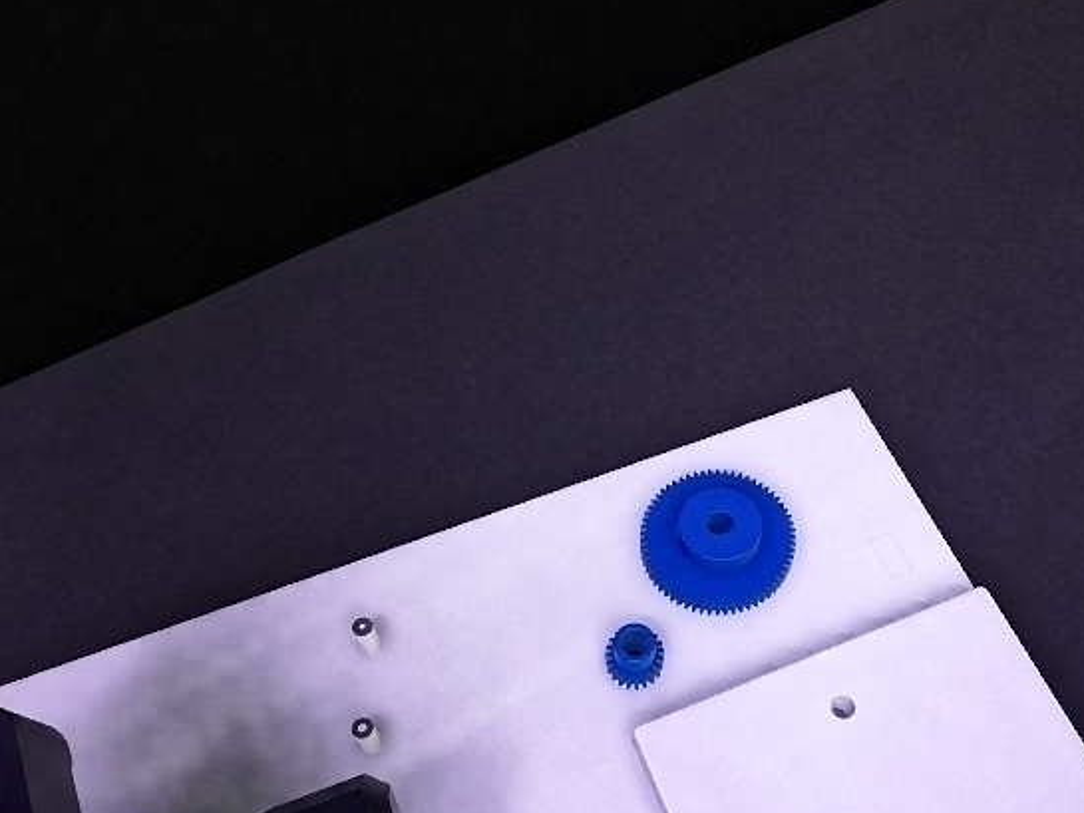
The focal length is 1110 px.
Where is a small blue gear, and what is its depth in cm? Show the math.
Position in the image: (621, 643)
Edge pixels: (634, 622), (634, 689)
Size in the image = 689 − 622 = 67 px
True size ≈ 2.7 cm
Depth = focal length × true size / size in the image = 1110 × 2.7 / 67 = 44.7 cm
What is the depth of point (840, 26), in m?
0.626
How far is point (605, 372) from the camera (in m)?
0.505
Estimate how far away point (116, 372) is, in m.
0.498
